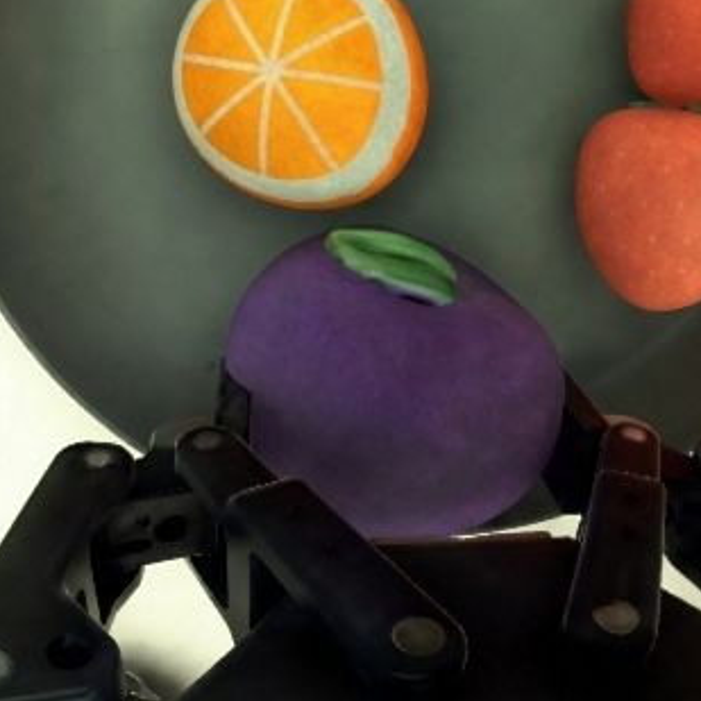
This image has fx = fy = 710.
Determine whether the orange at x=266, y=46 or point x=350, y=221 is closer to the camera.
=> orange at x=266, y=46
depth from camera for point x=386, y=429
[m] Number only.
=> 0.131
Where along the depth axis is point x=175, y=232, counting from the camera? [m] Number only.
=> 0.181
Point x=257, y=128 is how far from the orange at x=266, y=46? [m] Number only.
=> 0.017
